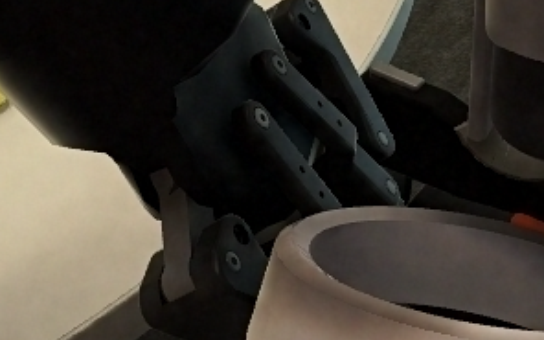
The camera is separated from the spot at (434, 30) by two hundred nine centimetres.
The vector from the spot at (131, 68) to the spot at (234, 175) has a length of four centimetres.
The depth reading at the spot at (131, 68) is thirty-two centimetres.
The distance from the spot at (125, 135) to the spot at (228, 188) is three centimetres.
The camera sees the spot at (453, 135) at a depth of forty-four centimetres.
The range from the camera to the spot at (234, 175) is thirty-four centimetres.
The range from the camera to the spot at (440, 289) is thirty-one centimetres.
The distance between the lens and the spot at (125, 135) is thirty-three centimetres.
